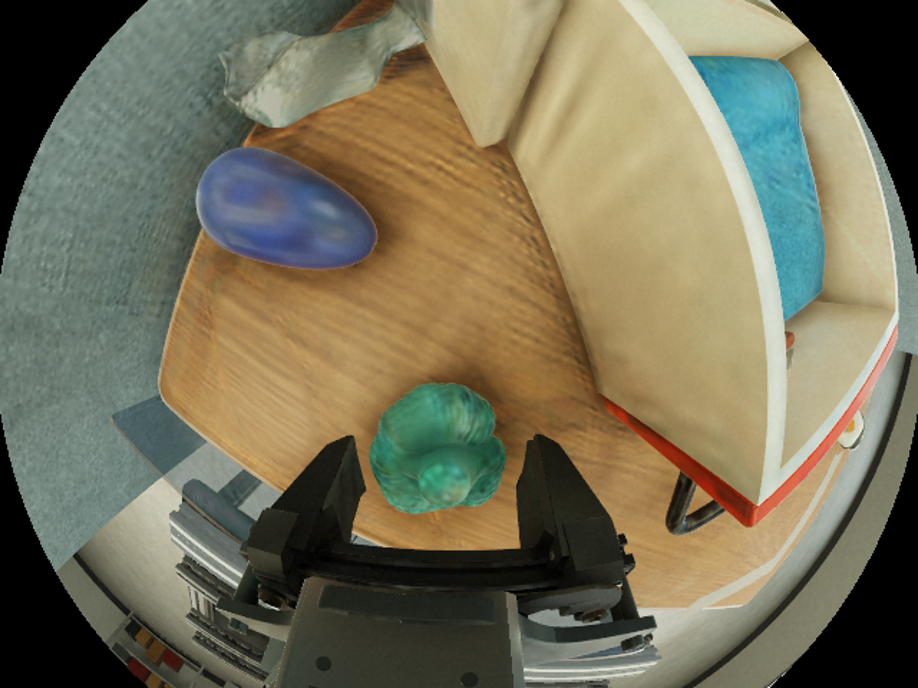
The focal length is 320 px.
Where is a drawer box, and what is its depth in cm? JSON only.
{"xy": [476, 46], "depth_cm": 5.7}
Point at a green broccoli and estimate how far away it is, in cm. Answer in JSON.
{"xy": [423, 433], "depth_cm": 10.0}
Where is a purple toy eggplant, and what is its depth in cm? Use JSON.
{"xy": [290, 228], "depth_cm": 8.2}
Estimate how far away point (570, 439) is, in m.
0.13
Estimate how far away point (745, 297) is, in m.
0.04
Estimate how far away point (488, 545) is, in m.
0.14
